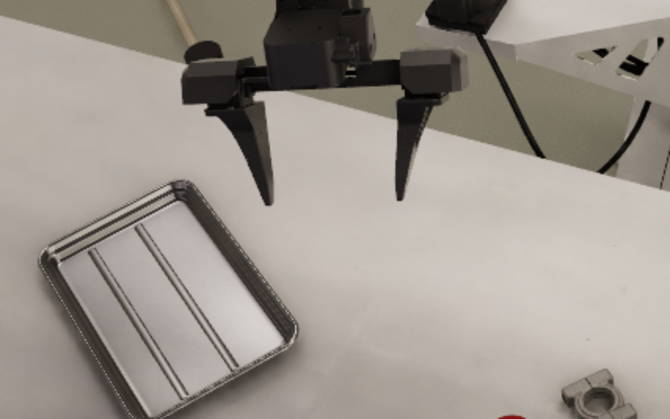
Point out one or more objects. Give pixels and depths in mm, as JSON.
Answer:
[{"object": "grey metal tray", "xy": [151, 344], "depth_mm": 1296}]

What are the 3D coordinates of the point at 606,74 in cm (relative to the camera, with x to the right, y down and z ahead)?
(25.5, -12.7, 148.5)

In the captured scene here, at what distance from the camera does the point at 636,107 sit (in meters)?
1.835

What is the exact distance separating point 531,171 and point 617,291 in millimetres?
155

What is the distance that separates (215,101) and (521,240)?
348mm

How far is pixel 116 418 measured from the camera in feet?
4.115

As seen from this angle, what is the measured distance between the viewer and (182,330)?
1.301 m

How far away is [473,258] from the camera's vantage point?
1.294 meters

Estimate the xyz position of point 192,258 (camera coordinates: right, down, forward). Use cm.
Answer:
(-12.1, 4.1, 135.6)

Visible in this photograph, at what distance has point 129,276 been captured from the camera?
4.447 ft

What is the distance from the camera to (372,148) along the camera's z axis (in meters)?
1.407

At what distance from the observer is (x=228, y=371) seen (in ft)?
4.138

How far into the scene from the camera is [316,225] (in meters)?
1.356
